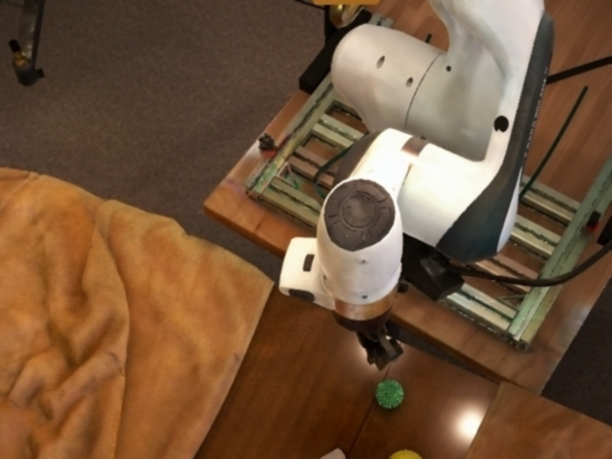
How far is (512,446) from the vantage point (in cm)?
136.6

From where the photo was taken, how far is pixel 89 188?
96.00 inches

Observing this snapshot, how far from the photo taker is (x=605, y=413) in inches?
84.69

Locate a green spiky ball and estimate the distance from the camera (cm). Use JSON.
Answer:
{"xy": [391, 396], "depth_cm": 137.3}

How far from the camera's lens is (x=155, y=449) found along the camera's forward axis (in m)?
1.374

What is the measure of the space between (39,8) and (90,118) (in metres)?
1.213

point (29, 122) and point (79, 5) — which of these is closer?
point (29, 122)

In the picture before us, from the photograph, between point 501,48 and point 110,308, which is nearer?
point 501,48

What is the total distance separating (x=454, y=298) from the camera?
1.487 m

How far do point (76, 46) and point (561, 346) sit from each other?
5.439ft

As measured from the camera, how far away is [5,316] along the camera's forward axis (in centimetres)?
146.4

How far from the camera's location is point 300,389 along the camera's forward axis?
1419mm

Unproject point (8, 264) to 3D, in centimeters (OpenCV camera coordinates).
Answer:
(-44.9, 5.3, 150.1)

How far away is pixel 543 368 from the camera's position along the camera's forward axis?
4.825 ft

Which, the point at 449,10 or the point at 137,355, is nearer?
the point at 449,10

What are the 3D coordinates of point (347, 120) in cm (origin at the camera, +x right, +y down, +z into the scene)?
(7.0, -18.5, 168.6)

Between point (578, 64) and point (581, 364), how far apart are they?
0.766 meters

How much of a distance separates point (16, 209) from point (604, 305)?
1358 millimetres
